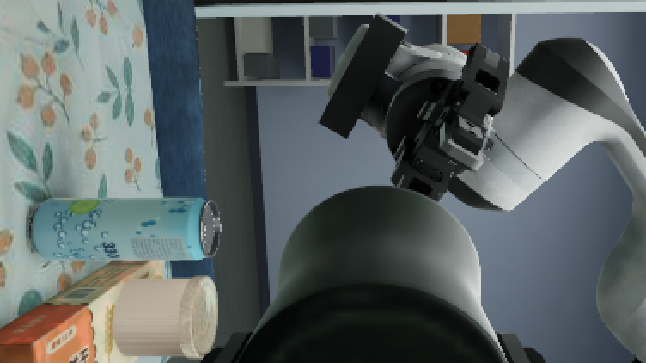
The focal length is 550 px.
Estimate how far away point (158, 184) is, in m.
0.724
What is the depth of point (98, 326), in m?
0.489
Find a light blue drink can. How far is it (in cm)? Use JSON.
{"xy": [127, 222], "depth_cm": 45.8}
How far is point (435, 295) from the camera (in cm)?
14.6
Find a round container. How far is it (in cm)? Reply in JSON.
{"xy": [141, 312], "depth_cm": 51.5}
